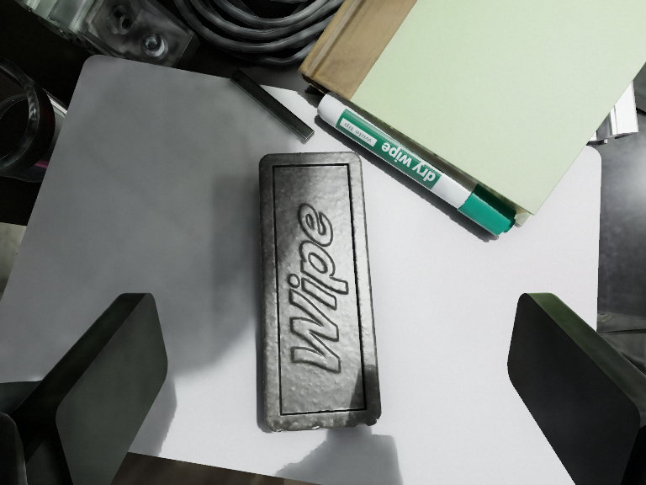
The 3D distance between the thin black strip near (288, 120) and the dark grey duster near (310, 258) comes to 8.5 cm.
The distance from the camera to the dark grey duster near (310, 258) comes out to 19.8 cm.
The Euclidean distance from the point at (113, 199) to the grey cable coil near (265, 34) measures 13.3 cm.
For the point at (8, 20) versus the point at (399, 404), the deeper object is the point at (8, 20).
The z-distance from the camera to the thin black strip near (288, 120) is 23.8 cm.
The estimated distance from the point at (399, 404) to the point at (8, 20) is 33.4 cm.
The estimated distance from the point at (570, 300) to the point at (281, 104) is 18.8 cm.
